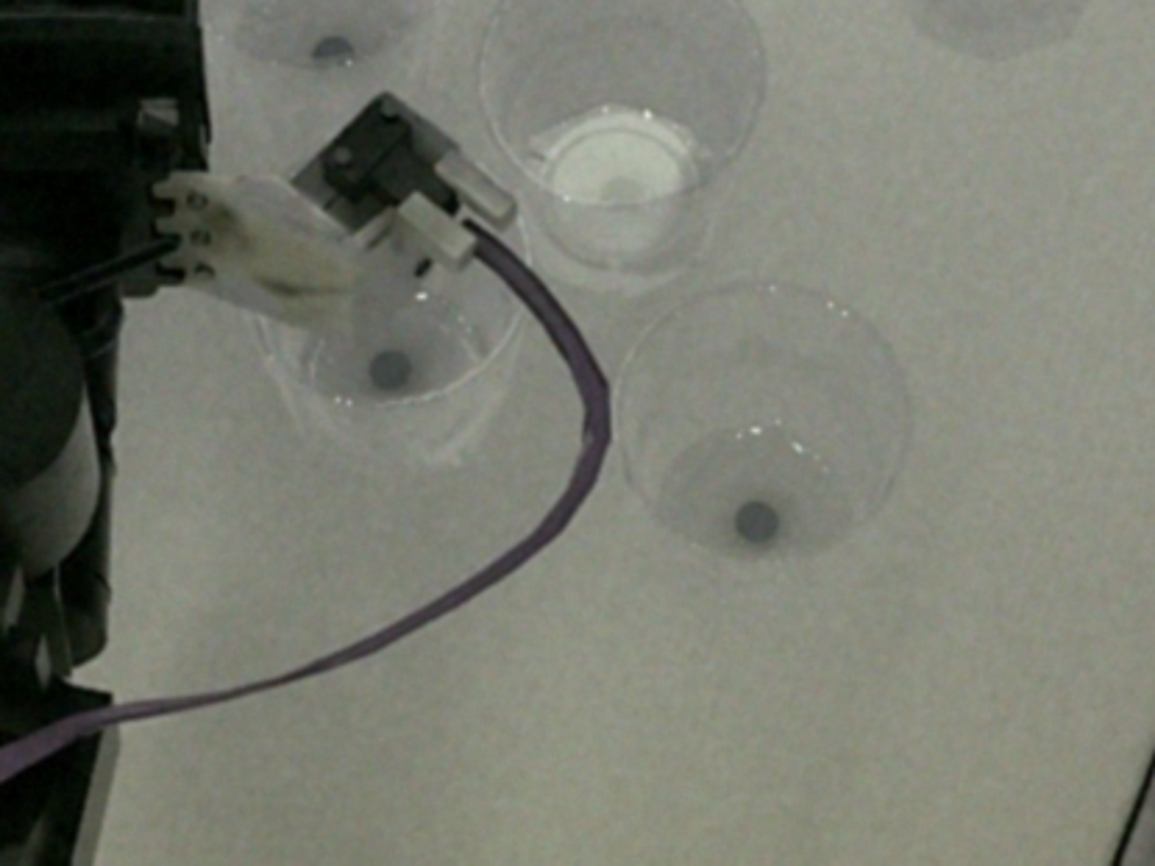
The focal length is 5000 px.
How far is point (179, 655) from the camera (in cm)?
144.7
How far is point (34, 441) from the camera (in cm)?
109.3
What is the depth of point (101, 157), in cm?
118.8
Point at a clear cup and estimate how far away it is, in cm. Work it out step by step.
Pixel: (772, 497)
Edges: (615, 453), (909, 453)
Apparent size = 909 - 615 = 294 px
Real size ≈ 8.1 cm
Depth = focal length × real size / apparent size = 5000 × 8.1 / 294 = 137.8 cm
